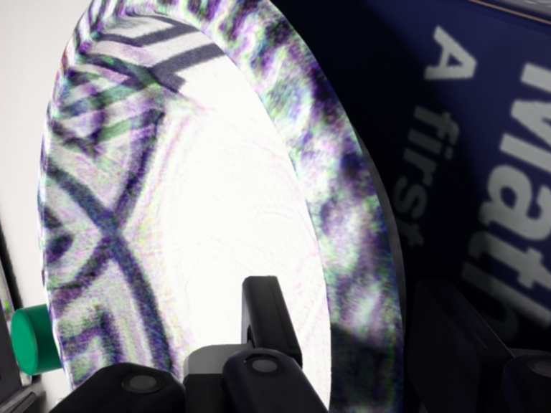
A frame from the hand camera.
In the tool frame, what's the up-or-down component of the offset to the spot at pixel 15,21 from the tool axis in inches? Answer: Up by 1.3 inches.
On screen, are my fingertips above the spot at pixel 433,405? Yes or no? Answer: Yes.
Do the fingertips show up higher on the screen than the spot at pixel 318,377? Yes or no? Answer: Yes.
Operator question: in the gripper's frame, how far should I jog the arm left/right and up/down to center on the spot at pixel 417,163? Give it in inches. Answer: Right by 0.7 inches and up by 1.2 inches.
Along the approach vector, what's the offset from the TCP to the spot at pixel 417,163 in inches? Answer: 0.5 inches.
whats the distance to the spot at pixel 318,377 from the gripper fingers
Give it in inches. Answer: 1.7 inches.
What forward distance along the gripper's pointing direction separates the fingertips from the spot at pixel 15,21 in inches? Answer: 12.8 inches.
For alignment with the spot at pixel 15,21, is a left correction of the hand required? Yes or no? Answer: Yes.
